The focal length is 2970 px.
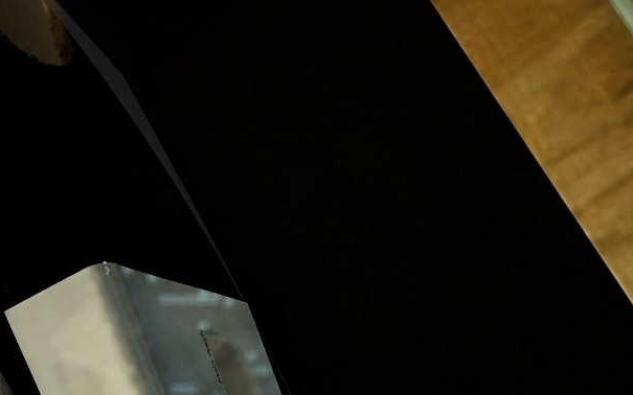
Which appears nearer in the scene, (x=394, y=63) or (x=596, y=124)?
(x=596, y=124)

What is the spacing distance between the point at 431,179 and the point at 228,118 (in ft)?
0.553

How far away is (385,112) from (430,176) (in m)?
0.062

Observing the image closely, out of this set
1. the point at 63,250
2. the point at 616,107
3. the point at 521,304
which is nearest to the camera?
the point at 616,107

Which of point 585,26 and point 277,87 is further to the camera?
point 277,87

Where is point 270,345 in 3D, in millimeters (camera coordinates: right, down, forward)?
(-34, 111, 2226)

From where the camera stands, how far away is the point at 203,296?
1254 mm

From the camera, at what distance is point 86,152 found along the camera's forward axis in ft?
5.192

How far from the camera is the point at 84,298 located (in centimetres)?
116.6

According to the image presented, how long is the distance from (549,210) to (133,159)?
1.807 feet

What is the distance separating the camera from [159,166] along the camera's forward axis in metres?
1.840

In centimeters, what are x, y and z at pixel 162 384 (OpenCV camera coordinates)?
(-6.0, 7.3, 116.4)

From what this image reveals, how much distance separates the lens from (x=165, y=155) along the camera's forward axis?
2194 mm

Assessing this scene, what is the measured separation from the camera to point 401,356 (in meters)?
2.198

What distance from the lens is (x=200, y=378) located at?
3.957 feet

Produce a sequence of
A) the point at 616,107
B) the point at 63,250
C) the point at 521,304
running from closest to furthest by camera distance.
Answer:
the point at 616,107 < the point at 63,250 < the point at 521,304

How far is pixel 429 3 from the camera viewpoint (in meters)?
2.254

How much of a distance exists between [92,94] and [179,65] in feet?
1.900

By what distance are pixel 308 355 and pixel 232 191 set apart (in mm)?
142

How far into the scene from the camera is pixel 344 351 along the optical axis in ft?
7.251

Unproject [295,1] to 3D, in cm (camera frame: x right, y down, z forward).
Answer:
(-1.6, -15.1, 228.2)

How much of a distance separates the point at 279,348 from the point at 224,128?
179 millimetres

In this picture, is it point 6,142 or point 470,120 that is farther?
point 470,120
